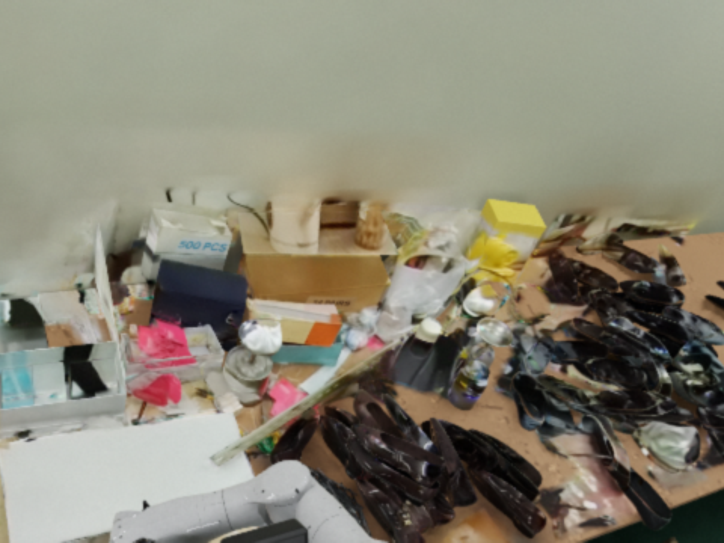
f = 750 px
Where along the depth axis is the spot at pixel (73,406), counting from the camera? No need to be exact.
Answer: I'd estimate 183 cm.
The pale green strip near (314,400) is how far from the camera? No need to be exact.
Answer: 215 cm.
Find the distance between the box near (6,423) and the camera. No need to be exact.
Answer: Depth: 178 cm.
